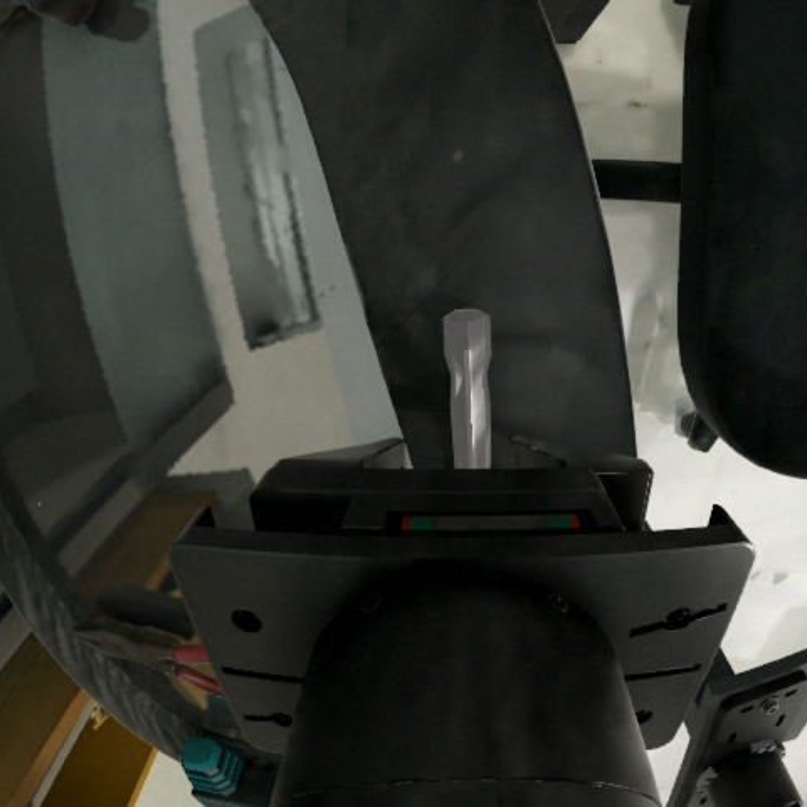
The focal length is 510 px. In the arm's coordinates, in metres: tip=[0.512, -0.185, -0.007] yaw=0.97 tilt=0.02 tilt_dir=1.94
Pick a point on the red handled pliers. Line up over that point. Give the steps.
Red handled pliers: at (86, 629)
Where the gripper would land: (458, 437)
Offset right in the image ≈ -0.227 m
Offset up in the image ≈ -0.131 m
Image right, in the arm's axes = (cos(yaw), sin(yaw)) = (cos(0.97), sin(0.97)) = (0.565, 0.825)
Image up, in the arm's axes = (-sin(yaw), cos(yaw)) = (-0.825, 0.565)
Move = offset right · image right + offset up · image up = -0.227 · (0.565, 0.825) + (-0.131) · (-0.825, 0.565) = (-0.020, -0.261) m
Goal = tip + move = (0.512, -0.185) + (-0.020, -0.261) = (0.492, -0.446) m
Length of the move = √((-0.020)² + (-0.261)²) = 0.262 m
Lined up before the move (within 0.02 m)? 0.262 ≥ 0.02, so no
